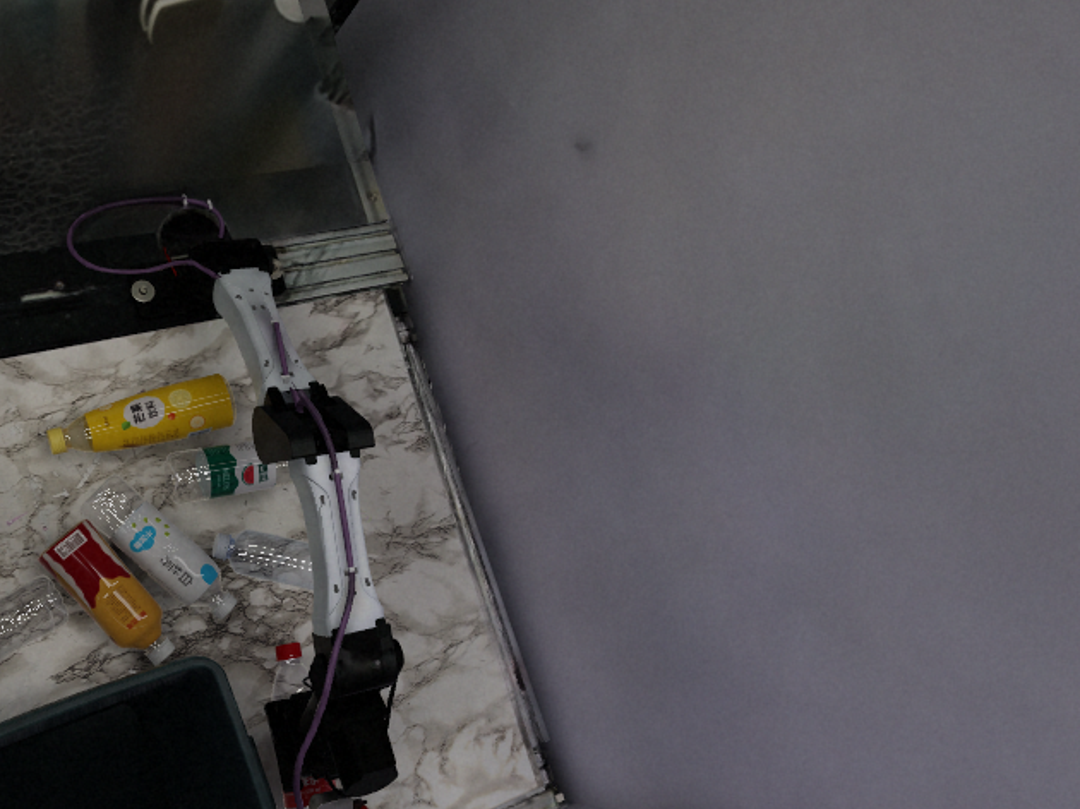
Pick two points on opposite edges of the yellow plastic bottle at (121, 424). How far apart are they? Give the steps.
Physical size ≈ 20.4 cm
Edge pixels: (61, 440), (232, 397)
Size in pixels = √((232 − 61)² + (440 − 397)²) = 176 px
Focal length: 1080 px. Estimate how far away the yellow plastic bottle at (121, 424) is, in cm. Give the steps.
Depth = focal length × physical size / size in pixels = 1080 × 20.4 / 176 = 125.2 cm
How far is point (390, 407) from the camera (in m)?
1.474
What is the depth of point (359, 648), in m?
1.068
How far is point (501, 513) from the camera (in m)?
1.463
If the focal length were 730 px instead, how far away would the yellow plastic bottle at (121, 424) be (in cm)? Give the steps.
Depth = focal length × physical size / size in pixels = 730 × 20.4 / 176 = 84.6 cm
